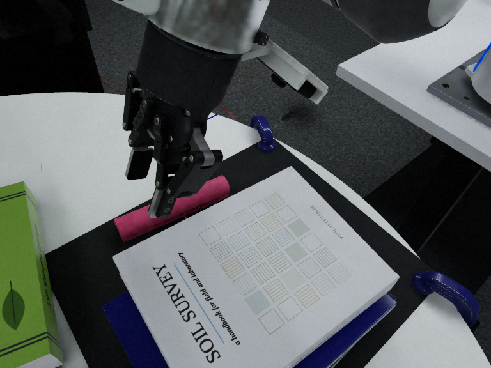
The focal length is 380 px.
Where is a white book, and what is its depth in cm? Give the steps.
Position in the image: (296, 266)
Opposite edges: (152, 337), (357, 233)
Apparent span = sqrt((357 - 152)**2 + (337 - 233)**2) = 230 px
Real span ~ 23.5 cm
Depth = focal length * real span / apparent span = 380 * 23.5 / 230 = 38.8 cm
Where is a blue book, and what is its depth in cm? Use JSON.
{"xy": [132, 328], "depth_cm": 37.7}
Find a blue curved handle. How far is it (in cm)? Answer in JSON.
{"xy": [467, 300], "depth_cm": 47.8}
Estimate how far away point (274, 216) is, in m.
0.431
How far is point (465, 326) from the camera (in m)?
0.488
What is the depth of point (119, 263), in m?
0.379
